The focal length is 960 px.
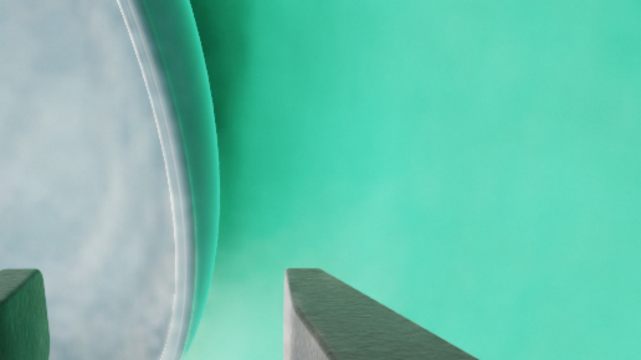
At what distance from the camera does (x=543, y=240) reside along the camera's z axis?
0.142 metres

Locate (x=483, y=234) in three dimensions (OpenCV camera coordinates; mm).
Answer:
(24, 8, 147)

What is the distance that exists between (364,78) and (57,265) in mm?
90

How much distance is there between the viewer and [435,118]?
5.50 inches

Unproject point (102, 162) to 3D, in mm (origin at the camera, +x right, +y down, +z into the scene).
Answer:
(-40, -3, 174)

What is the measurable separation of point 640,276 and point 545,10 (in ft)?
0.134

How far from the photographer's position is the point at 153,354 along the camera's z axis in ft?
0.568

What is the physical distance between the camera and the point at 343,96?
0.146m

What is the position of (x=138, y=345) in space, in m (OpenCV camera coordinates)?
(-0.035, 0.031, 0.181)

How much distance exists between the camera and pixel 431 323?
6.41 inches

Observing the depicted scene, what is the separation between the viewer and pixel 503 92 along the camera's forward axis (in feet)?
0.432

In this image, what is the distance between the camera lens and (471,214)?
0.146 m

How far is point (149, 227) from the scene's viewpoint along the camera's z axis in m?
0.171

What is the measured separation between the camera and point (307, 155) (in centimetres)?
15.6
